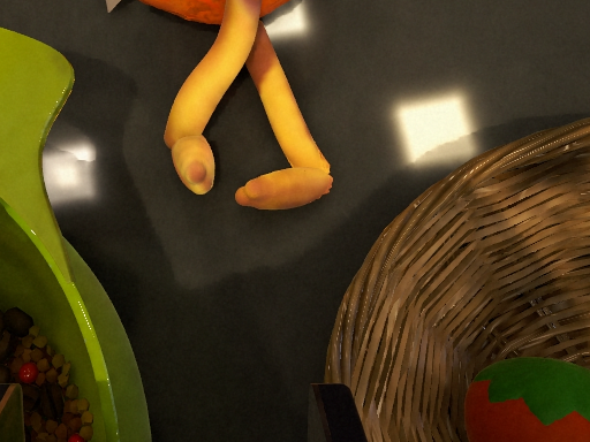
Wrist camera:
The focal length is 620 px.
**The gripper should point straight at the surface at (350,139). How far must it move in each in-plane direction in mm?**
62 right, then 29 up

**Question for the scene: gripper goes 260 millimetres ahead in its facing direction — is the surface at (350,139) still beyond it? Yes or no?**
No.

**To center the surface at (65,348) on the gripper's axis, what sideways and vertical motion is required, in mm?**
43 left, then 37 down

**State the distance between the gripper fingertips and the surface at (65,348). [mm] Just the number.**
104

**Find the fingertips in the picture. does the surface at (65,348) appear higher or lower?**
Higher.

